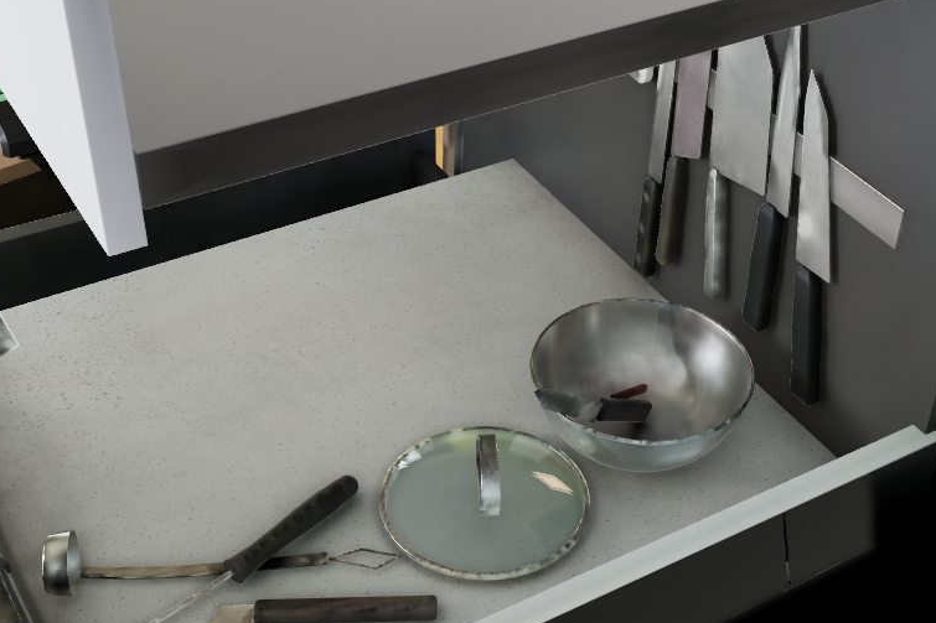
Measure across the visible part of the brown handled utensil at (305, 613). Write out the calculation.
Actual span ≈ 17.1 cm
Edge pixels: (212, 622), (437, 601)
Span in pixels = sqrt((437 - 212)^2 + (622 - 601)^2) = 226 px
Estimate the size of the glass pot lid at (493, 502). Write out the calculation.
Actual span ≈ 17.4 cm
Edge pixels: (379, 502), (589, 502)
Span in pixels = 589 - 379 = 210 px
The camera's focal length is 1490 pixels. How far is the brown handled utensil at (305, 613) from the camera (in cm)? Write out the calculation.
Distance from the camera = focal length * actual span / span in pixels = 1490 * 17.1 / 226 = 112.7 cm
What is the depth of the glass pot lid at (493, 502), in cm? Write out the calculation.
Distance from the camera = focal length * actual span / span in pixels = 1490 * 17.4 / 210 = 123.5 cm
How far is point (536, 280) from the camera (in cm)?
149.6
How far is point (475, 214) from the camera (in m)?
1.58
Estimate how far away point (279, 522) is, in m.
1.19
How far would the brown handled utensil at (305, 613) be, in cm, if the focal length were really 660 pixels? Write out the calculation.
Distance from the camera = focal length * actual span / span in pixels = 660 * 17.1 / 226 = 49.9 cm
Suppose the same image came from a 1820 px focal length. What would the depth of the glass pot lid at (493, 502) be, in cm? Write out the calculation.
Distance from the camera = focal length * actual span / span in pixels = 1820 * 17.4 / 210 = 150.8 cm
